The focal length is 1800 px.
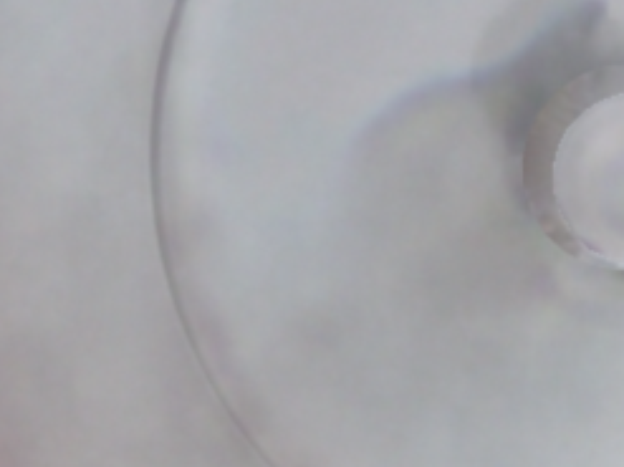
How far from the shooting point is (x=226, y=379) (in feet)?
0.497

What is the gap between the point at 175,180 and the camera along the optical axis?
0.491 feet

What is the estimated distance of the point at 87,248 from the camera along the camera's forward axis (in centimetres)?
15.4

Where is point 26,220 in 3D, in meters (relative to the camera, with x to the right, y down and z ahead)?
(-0.024, -0.001, 0.155)

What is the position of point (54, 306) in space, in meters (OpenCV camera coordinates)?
(-0.022, 0.006, 0.156)

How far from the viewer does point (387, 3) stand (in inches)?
5.74

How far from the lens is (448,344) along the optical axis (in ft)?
0.489

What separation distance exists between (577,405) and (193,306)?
0.109 feet

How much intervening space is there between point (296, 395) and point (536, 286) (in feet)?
0.073

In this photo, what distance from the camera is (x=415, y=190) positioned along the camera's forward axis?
14.7cm

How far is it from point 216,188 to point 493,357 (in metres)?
0.027

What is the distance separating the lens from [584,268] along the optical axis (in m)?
0.147

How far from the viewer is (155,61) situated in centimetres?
15.1

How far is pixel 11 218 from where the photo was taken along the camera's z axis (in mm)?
155

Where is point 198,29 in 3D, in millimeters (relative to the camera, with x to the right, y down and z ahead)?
(-9, -17, 148)

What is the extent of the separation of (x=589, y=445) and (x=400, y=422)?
0.016 meters
